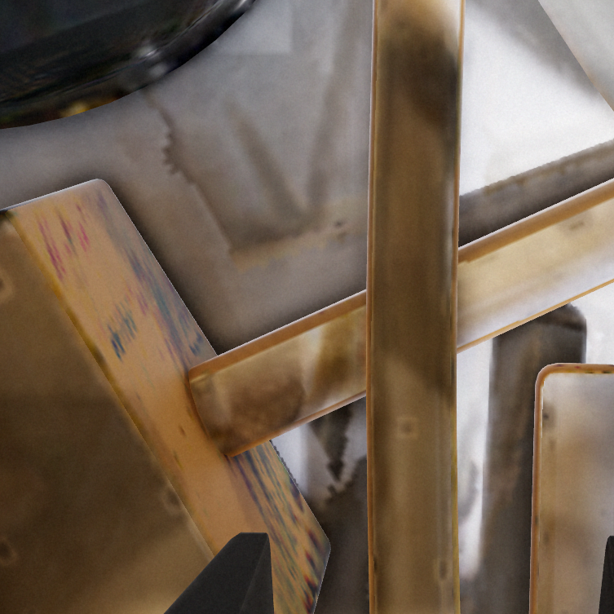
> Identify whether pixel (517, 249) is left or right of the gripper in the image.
right
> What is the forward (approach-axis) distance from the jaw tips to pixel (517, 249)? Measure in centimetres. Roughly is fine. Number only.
7
